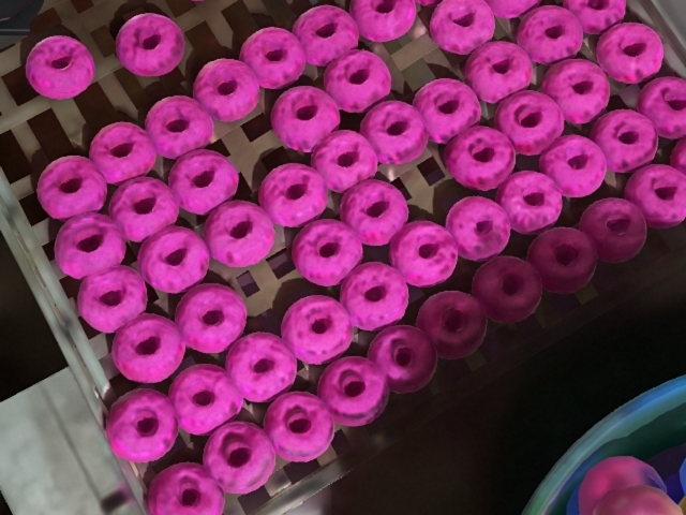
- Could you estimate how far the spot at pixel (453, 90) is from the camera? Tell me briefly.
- Looks like 112.0cm.
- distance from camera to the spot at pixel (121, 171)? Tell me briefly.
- The spot at pixel (121, 171) sits about 107.6cm away.
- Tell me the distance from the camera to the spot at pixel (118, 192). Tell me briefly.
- Maybe 107.5cm.
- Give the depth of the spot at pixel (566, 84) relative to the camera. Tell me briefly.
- 112.8cm from the camera.
